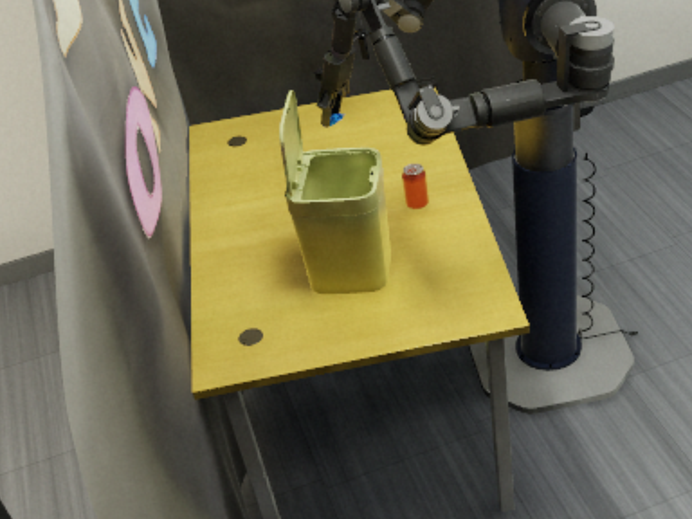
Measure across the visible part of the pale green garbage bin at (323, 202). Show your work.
True span: about 22.9 cm
Opposite edges: (285, 196), (383, 186)
Span in pixels = sqrt((383 - 285)^2 + (196 - 186)^2) = 99 px
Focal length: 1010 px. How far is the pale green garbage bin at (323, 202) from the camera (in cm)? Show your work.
Depth = focal length * true span / span in pixels = 1010 * 22.9 / 99 = 233.6 cm
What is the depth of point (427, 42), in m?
3.70
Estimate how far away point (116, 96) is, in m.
1.90
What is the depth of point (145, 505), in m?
1.72
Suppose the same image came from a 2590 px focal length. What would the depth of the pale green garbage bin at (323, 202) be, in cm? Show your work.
Depth = focal length * true span / span in pixels = 2590 * 22.9 / 99 = 599.1 cm
